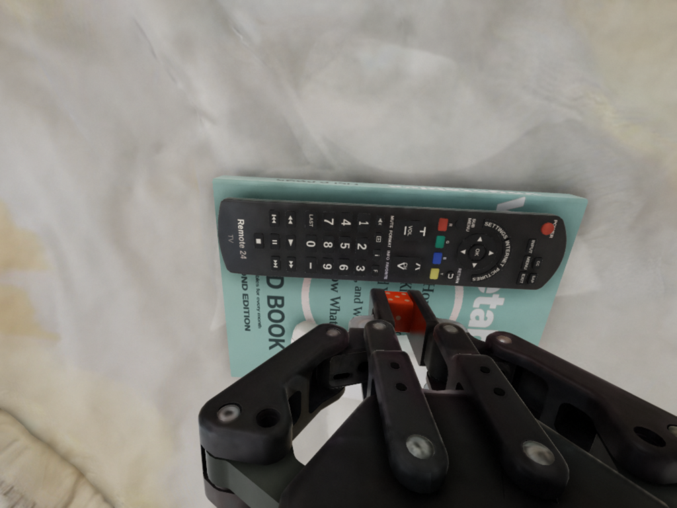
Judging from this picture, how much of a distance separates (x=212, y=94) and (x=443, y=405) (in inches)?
8.56

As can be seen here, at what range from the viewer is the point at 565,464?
0.064 metres

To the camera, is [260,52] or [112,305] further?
[112,305]

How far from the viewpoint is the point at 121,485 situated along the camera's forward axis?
307mm

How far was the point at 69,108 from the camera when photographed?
8.44 inches

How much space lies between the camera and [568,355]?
27.1 centimetres

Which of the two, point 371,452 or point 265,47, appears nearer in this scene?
point 371,452

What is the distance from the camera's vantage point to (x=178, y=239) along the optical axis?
24.3cm

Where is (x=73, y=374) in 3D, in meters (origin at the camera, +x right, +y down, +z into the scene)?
(-0.237, 0.107, 0.275)

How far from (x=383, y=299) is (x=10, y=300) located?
0.325 metres

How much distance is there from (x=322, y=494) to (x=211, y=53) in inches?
9.15

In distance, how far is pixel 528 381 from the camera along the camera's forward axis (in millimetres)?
114

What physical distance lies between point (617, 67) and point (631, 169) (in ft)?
0.208

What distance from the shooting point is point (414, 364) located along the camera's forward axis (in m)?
0.206

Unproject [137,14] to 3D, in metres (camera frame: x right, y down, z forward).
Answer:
(-0.123, -0.146, 0.189)

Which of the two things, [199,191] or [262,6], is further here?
[199,191]

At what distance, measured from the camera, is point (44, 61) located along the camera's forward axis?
20.6cm

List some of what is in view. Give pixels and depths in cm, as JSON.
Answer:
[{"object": "black tv remote", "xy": [350, 237], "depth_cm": 18.8}]
